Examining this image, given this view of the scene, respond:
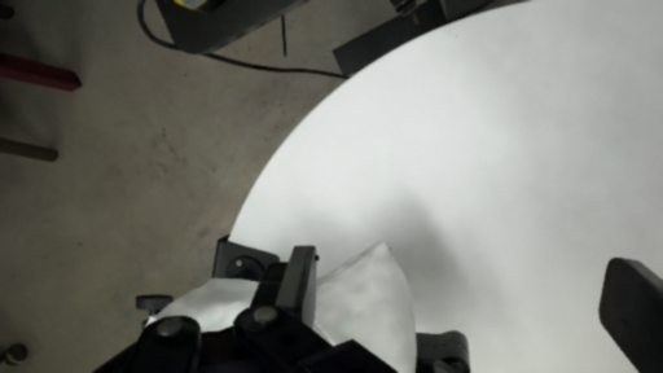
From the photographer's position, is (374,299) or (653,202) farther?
(653,202)

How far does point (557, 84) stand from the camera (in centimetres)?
56.6

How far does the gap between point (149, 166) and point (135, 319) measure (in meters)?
0.46

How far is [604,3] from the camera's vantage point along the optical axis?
1.794ft

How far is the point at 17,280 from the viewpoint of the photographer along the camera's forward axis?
1.61 m

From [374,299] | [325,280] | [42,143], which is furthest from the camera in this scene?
[42,143]

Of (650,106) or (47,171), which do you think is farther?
(47,171)

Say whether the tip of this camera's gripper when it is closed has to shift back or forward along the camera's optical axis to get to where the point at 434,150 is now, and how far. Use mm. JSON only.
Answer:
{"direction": "forward", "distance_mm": 436}

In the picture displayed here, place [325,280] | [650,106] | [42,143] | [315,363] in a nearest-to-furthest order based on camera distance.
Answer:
[315,363]
[325,280]
[650,106]
[42,143]

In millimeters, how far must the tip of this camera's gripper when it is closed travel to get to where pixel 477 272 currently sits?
467

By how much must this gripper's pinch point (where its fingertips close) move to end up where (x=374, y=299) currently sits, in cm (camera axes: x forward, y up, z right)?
(26.8, -7.0, -0.2)

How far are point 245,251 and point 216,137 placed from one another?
0.81m

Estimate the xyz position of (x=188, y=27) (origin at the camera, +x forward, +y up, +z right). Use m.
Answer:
(0.498, 0.151, -0.136)

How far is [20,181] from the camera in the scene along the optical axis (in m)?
1.57

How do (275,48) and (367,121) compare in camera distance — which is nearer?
(367,121)

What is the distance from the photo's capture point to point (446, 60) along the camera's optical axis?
1.930 ft

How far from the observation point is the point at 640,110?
1.809ft

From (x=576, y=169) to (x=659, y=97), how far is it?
0.353 ft

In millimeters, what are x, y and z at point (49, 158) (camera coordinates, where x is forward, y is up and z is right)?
(1510, 80, -813)

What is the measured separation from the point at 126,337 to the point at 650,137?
1464mm

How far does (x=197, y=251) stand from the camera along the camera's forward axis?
4.814ft

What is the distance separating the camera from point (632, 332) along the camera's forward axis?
13.5cm

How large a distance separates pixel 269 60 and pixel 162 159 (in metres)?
0.41

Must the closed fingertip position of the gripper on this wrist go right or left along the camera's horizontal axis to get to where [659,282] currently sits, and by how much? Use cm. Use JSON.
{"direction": "right", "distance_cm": 4.5}

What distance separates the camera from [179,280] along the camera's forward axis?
1.49 m

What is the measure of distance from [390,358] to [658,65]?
0.42 m

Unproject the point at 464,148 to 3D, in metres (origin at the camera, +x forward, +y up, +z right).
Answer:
(0.595, 0.043, 0.151)
